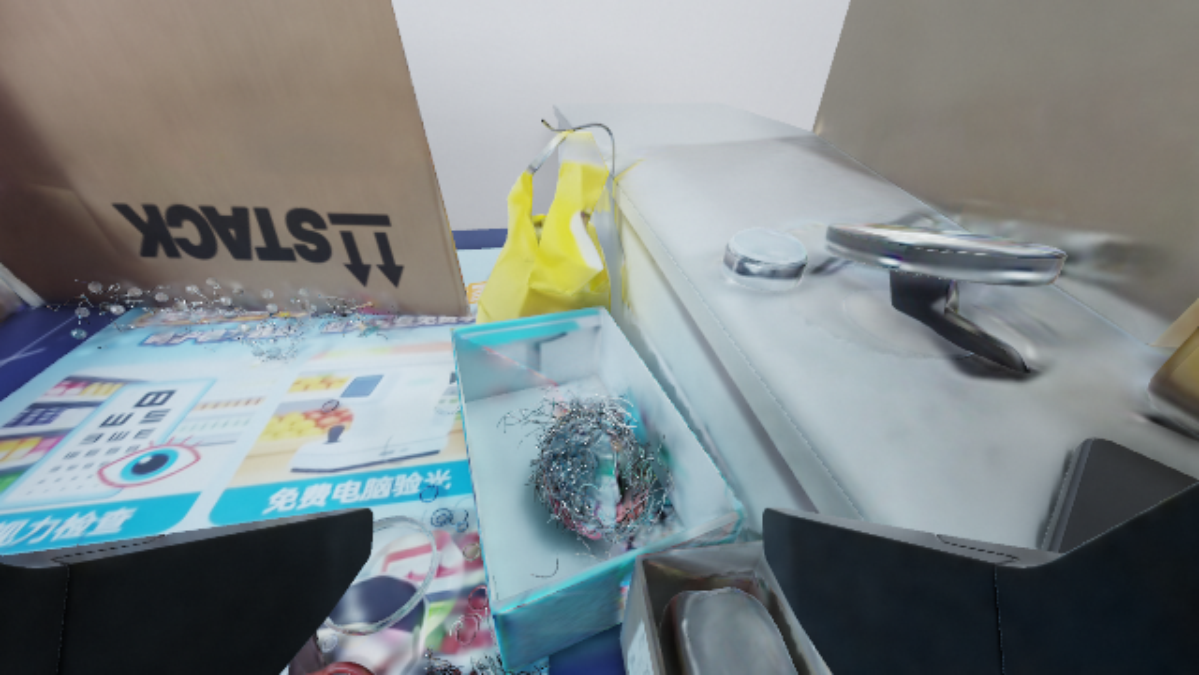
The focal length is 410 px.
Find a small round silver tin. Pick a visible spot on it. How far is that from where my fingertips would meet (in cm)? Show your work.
Where the fingertips would meet: at (568, 536), depth ≈ 9.1 cm
Small round silver tin: at (769, 254), depth ≈ 29.1 cm
Ahead = object depth - fingertip depth = 29.1 - 9.1 = 20.0 cm
Right of the fingertips ≈ 12.7 cm
Down from the fingertips ≈ -10.3 cm
Total distance = √(ahead² + right² + down²) = √(20.0² + 12.7² + (-10.3)²) = 25.8 cm
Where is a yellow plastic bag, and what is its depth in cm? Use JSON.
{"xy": [557, 276], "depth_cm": 46.3}
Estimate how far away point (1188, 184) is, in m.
0.24
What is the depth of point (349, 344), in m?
0.57
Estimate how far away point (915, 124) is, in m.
0.49
